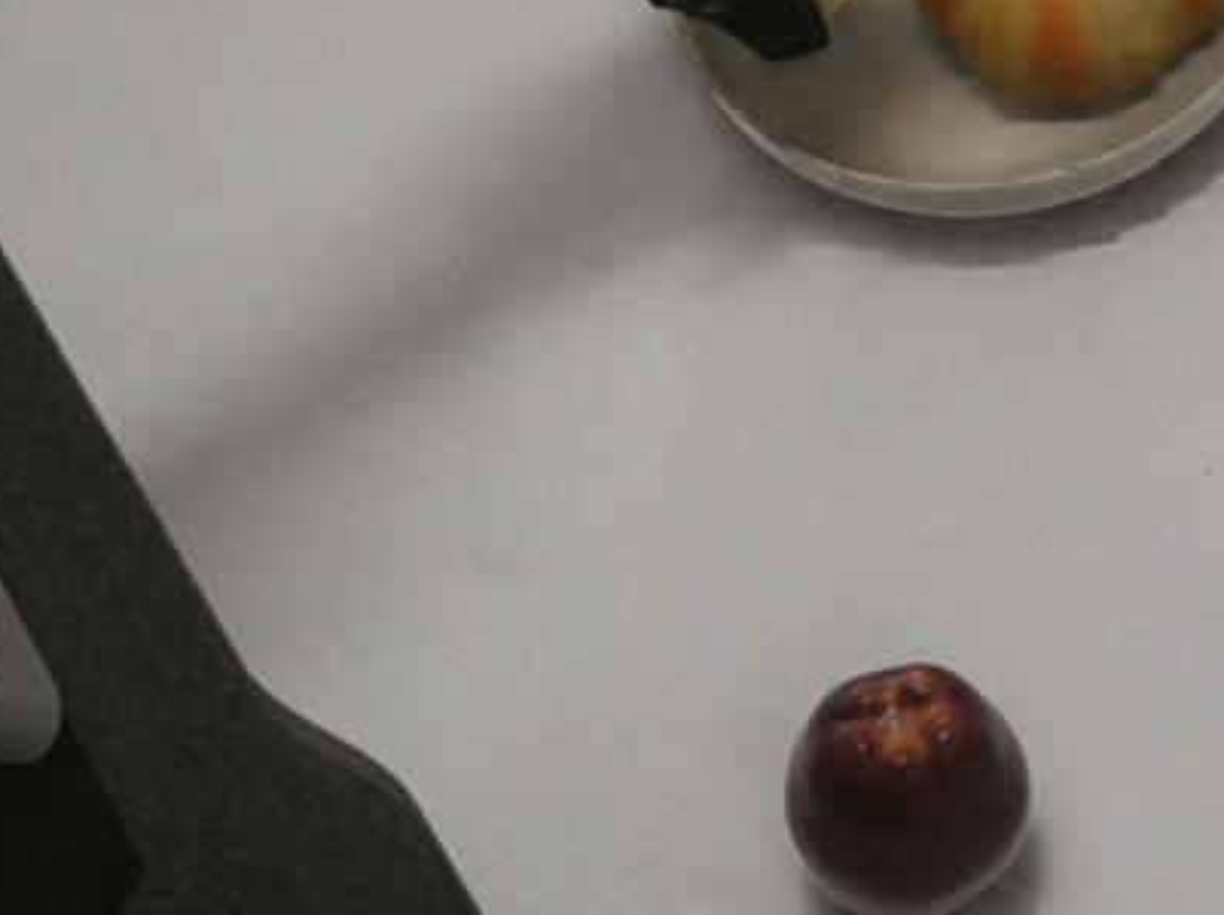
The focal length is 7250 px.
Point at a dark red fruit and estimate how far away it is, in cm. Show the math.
Pixel: (920, 748)
Opposite edges: (784, 788), (1031, 788)
Apparent span = 1031 − 784 = 247 px
Physical span ≈ 7.4 cm
Depth = focal length × physical span ÷ apparent span = 7250 × 7.4 ÷ 247 = 217.2 cm
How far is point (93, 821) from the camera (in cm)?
223.2
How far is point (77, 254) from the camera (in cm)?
237.0
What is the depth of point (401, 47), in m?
2.402
